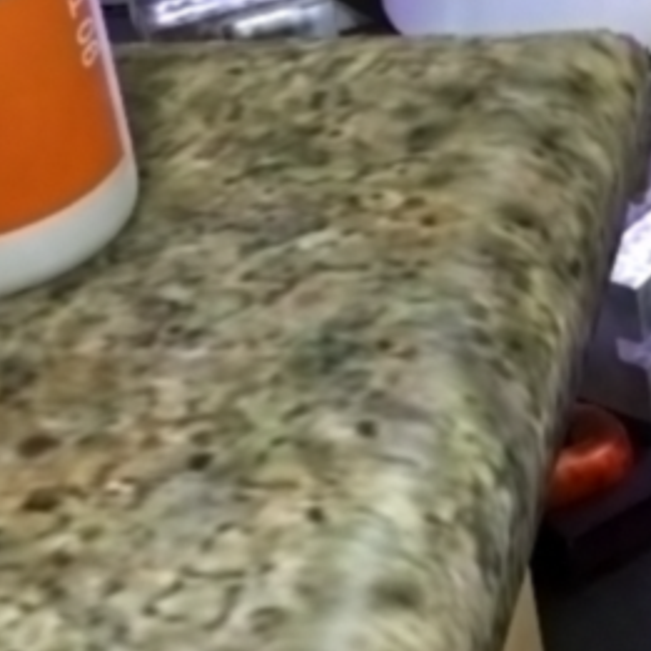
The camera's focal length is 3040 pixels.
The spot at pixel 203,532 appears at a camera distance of 418 mm.
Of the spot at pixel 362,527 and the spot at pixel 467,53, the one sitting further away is the spot at pixel 467,53.
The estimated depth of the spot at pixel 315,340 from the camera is 454 mm.
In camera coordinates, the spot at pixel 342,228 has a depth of 480 mm.
